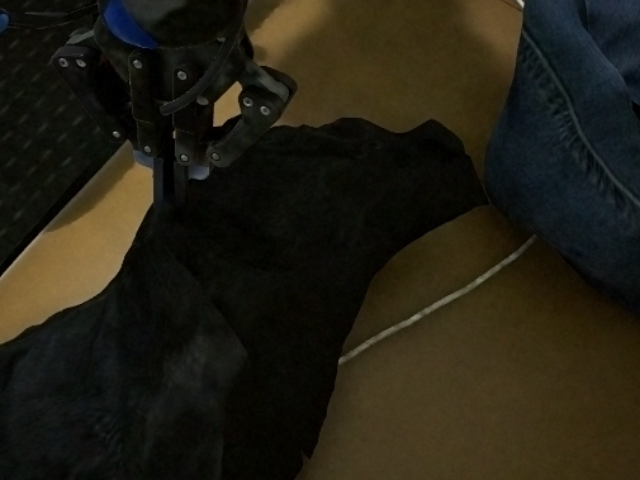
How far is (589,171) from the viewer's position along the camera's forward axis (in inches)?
39.38

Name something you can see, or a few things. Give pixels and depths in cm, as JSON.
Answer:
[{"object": "white cable", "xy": [347, 356], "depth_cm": 100.4}]

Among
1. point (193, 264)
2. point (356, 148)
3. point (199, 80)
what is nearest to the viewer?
point (199, 80)

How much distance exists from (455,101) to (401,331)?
206mm

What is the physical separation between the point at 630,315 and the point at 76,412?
35.9cm

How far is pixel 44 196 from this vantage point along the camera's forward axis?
1695mm

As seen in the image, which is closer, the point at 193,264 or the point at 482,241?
the point at 193,264

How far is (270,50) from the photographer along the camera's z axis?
1.192 metres

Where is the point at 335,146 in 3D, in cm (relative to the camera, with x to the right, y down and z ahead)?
(0.9, -5.5, 97.7)

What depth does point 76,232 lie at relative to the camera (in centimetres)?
109.4

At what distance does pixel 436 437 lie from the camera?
0.990 meters

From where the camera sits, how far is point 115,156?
1.166 meters

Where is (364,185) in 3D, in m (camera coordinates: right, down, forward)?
(0.025, -0.031, 0.963)

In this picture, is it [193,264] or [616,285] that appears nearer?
[193,264]

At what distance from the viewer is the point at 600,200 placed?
0.994 m

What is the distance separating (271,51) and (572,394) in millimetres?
342

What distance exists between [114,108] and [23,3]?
1.003 metres

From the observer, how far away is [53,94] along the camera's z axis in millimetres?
1782
